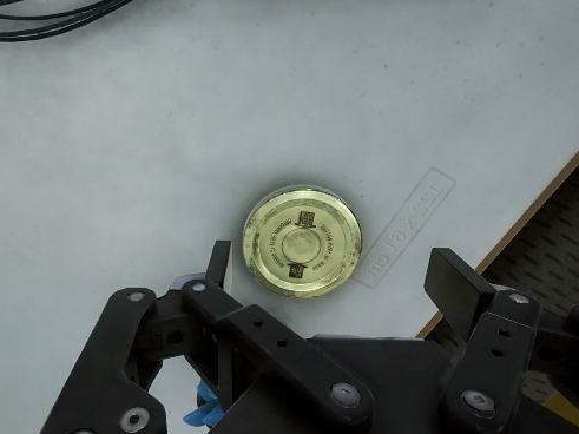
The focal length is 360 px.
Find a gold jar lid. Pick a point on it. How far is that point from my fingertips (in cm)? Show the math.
Where the fingertips would meet: pixel (324, 249), depth ≈ 17.0 cm
Gold jar lid: pixel (298, 255), depth ≈ 19.7 cm
Forward = object depth − fingertip depth = 19.7 − 17.0 = 2.7 cm
Right of the fingertips ≈ -0.8 cm
Down from the fingertips ≈ 0.6 cm
Distance = √(forward² + right² + down²) = √(2.7² + (-0.8)² + 0.6²) = 2.9 cm
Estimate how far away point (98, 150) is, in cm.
19.2
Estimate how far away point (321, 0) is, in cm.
16.5
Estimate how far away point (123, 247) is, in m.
0.211
